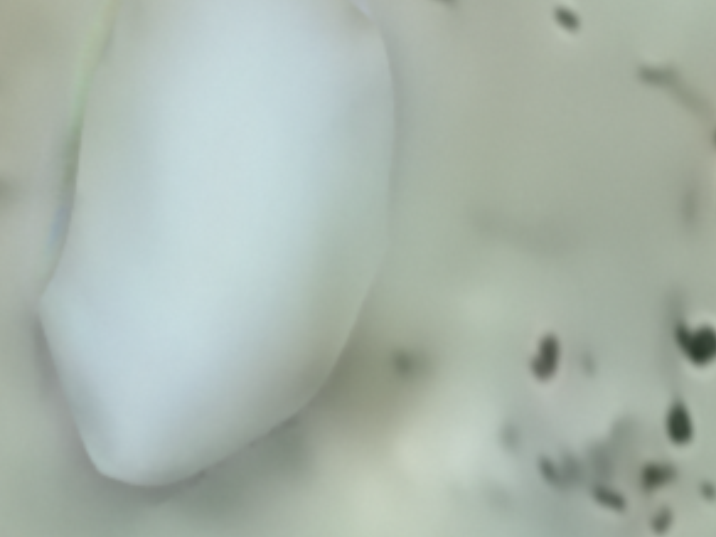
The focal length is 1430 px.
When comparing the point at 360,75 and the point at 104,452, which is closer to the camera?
the point at 104,452

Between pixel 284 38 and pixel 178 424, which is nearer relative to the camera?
pixel 178 424

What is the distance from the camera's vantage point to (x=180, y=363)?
1.657 ft

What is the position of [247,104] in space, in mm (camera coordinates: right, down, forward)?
(-43, -63, 551)

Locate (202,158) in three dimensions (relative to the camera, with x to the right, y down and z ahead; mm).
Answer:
(-58, -41, 534)

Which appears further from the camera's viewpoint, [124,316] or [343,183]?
[343,183]

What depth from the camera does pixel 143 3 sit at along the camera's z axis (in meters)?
0.571

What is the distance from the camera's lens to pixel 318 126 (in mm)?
564

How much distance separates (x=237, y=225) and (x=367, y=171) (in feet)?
0.233

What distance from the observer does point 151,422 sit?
1.637ft

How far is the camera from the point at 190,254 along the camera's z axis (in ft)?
1.684

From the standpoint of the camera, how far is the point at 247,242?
522 millimetres

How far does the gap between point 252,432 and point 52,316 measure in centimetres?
8.5

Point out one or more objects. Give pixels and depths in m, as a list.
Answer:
- white stuffing wad [153,360]: 0.504 m

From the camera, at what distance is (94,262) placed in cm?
52.0

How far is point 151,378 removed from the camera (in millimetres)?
502

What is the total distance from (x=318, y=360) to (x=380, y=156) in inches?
3.62

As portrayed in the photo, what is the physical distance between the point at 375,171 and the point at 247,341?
0.098 m
